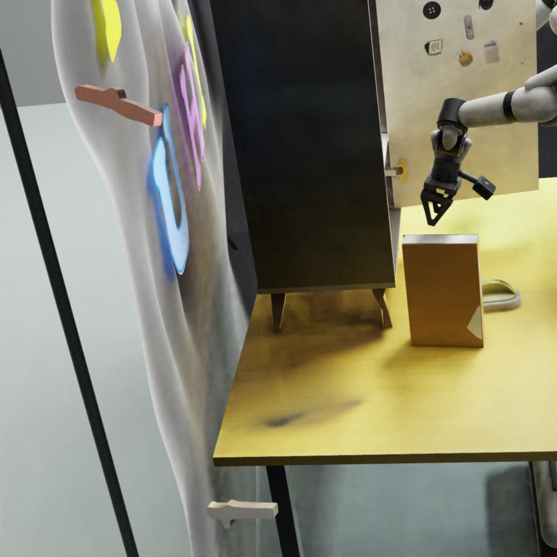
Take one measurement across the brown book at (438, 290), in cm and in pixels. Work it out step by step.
True size ≈ 16.5 cm
Edges: (406, 293), (482, 288)
Size in pixels = √((482 − 406)² + (293 − 288)²) = 76 px
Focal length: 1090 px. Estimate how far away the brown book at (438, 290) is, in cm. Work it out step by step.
Depth = focal length × true size / size in pixels = 1090 × 16.5 / 76 = 236.6 cm
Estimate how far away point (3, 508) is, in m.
3.353
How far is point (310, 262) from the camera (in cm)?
247.1
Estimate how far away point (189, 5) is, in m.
3.245
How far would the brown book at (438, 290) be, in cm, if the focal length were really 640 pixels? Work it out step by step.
Depth = focal length × true size / size in pixels = 640 × 16.5 / 76 = 138.9 cm
